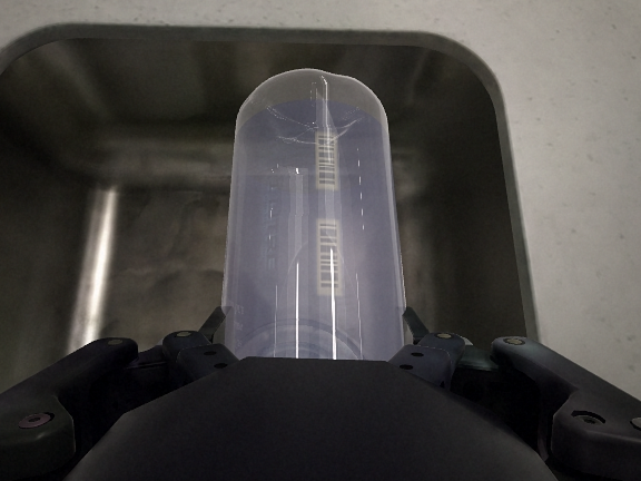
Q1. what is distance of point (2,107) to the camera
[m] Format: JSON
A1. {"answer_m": 0.267}

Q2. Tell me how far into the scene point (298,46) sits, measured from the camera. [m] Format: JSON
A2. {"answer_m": 0.273}

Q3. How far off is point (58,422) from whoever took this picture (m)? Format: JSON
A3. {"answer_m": 0.088}

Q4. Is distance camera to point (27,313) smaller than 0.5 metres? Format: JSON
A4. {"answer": true}

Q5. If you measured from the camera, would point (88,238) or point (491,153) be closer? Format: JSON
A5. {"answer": "point (491,153)"}

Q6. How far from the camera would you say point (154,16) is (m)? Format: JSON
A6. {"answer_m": 0.249}

